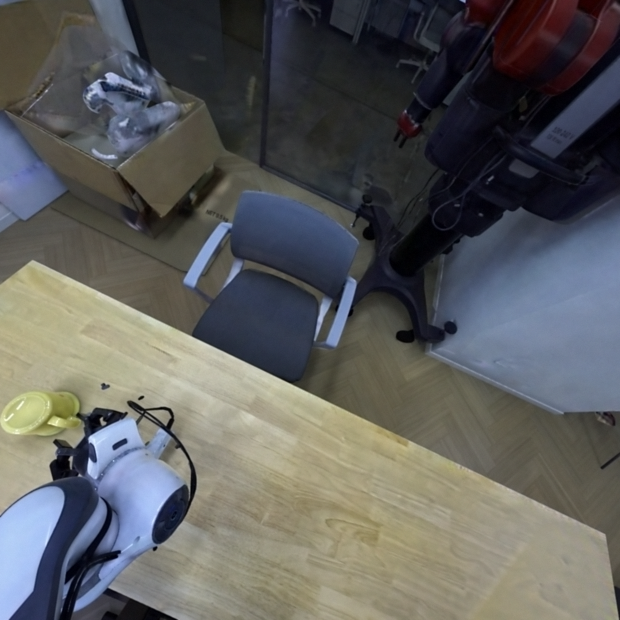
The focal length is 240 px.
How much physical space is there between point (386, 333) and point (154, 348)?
4.551 ft

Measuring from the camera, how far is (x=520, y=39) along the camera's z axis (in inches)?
21.90

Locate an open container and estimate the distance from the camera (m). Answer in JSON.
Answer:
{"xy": [82, 76], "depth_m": 1.194}

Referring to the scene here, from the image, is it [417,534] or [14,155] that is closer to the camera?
[417,534]

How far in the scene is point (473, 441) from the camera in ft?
4.889

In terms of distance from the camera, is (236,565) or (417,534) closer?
(236,565)

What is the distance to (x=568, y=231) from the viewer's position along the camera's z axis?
1.048 m

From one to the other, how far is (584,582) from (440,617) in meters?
0.471

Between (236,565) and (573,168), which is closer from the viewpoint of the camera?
(236,565)

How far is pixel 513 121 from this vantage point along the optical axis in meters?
0.733

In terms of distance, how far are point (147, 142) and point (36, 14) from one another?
22.75 inches

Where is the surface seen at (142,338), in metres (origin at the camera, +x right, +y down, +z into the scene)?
(-0.475, 0.080, 0.683)

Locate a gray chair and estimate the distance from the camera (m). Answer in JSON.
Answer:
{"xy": [243, 323], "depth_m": 1.006}

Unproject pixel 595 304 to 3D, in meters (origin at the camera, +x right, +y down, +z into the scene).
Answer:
(1.063, -0.021, 0.896)

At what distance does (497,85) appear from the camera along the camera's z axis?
0.676m

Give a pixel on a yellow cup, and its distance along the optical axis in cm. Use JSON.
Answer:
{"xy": [54, 411], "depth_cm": 52.0}

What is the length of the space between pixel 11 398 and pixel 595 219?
1.967 metres

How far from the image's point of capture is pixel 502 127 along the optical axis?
746 millimetres

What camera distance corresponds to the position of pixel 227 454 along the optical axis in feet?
2.021

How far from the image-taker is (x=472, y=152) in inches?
32.41
